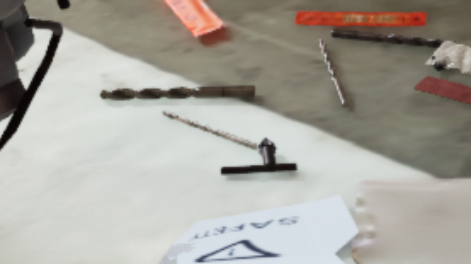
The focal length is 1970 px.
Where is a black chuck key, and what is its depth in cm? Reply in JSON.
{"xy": [267, 154], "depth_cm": 142.5}
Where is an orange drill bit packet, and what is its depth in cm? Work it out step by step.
Position in the image: (412, 16)
Endpoints: (296, 18), (425, 18)
Apparent size = 425 − 296 = 129 px
True size ≈ 10.5 cm
Depth = focal length × true size / apparent size = 1970 × 10.5 / 129 = 160.3 cm
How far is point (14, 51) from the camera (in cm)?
119.9
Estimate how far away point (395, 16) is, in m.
1.613
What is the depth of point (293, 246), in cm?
133.7
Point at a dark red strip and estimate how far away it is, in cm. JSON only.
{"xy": [470, 94], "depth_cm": 149.8}
